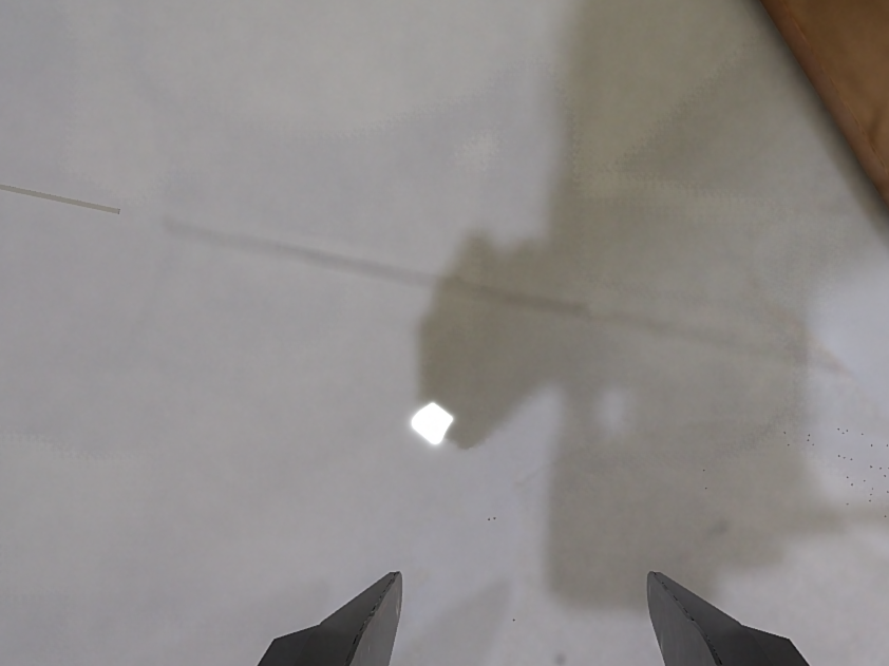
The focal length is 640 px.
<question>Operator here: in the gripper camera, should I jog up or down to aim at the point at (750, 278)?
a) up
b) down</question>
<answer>a)</answer>
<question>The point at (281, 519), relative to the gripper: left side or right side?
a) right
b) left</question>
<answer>b)</answer>
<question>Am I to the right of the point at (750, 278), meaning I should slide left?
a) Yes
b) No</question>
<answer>b)</answer>
